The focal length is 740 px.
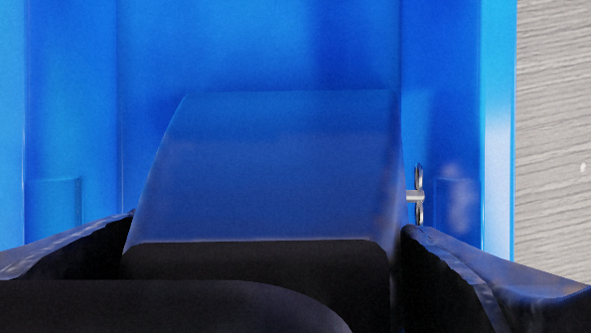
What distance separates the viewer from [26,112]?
20.8 cm

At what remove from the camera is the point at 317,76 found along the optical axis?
1.052 feet

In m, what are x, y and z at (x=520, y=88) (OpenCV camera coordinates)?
(0.101, -0.035, 0.327)

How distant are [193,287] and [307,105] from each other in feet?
0.729

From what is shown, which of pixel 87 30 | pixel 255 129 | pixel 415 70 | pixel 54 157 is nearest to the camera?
pixel 255 129

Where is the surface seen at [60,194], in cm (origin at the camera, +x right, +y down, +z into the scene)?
(-7.7, 0.9, 24.2)

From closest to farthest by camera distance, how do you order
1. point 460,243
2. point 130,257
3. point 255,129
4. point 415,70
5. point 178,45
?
point 130,257
point 460,243
point 255,129
point 415,70
point 178,45

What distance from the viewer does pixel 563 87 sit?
0.328 metres

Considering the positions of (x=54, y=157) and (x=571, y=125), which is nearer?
(x=54, y=157)

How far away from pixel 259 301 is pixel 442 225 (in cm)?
23.8

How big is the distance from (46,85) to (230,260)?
14.7 cm

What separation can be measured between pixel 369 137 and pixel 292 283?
89 mm

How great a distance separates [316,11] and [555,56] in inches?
4.29

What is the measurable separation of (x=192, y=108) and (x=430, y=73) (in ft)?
0.290

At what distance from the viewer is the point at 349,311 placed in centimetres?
9.8

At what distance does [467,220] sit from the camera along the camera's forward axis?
0.742 feet

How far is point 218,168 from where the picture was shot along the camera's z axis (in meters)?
0.149

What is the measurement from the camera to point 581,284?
0.088m

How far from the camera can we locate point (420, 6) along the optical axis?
0.285 m

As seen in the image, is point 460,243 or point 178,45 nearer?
point 460,243

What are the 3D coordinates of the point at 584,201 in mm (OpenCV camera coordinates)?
(130, 16, 329)

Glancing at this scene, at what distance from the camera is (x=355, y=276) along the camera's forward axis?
9.8cm

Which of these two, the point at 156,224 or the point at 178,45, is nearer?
the point at 156,224
